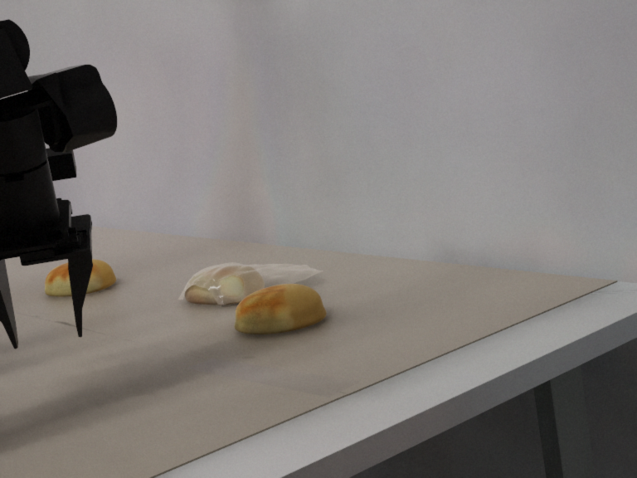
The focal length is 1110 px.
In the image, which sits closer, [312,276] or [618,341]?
[618,341]

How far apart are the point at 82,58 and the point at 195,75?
1.194 feet

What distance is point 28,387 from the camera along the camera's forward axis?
1.11 metres

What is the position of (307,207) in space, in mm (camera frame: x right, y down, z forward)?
(-16, -45, 1590)

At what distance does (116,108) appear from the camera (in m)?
1.95

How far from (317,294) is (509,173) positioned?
0.27 meters

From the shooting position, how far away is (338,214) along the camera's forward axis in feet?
5.05

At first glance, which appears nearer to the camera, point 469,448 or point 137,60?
point 469,448

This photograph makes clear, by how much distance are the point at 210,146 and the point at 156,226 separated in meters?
0.25

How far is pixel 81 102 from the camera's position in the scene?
0.98 m

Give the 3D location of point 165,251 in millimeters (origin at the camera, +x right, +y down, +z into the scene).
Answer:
(-238, 20, 1722)

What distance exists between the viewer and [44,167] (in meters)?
0.97

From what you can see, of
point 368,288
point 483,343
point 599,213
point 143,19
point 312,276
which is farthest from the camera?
point 143,19

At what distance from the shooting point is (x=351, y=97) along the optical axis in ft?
4.79

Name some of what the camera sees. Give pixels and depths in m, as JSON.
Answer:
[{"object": "pale bun", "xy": [225, 280], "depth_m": 1.326}, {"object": "yellow bun", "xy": [273, 304], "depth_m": 1.167}]

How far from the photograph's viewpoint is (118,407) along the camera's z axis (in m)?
1.00

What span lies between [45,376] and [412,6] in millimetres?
609

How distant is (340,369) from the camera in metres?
1.01
